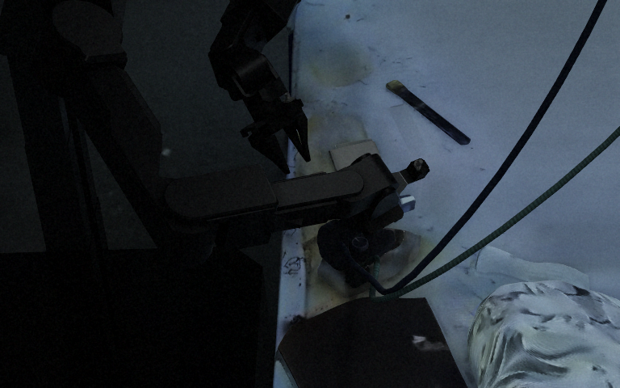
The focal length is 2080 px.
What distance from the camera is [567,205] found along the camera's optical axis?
349.5 centimetres

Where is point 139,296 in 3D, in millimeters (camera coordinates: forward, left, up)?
(4110, 337, -201)

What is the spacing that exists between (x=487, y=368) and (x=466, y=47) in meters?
0.834

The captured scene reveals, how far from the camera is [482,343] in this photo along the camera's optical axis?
3.224 m

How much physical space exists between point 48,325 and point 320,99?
750 mm

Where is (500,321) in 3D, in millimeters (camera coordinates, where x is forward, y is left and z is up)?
(3232, -296, -197)

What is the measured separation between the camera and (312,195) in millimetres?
3101

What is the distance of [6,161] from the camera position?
15.879 ft

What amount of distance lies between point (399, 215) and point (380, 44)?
0.678m

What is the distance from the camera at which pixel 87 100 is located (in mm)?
3147

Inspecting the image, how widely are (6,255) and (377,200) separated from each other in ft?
4.210

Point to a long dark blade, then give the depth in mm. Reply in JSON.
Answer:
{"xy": [429, 114], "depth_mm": 3694}

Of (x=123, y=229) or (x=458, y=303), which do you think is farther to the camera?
(x=123, y=229)

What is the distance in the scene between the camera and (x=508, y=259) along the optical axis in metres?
3.386

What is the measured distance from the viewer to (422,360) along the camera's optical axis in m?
3.250

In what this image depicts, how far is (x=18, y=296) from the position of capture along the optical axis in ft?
13.565

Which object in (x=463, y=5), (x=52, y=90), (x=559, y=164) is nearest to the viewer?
(x=52, y=90)
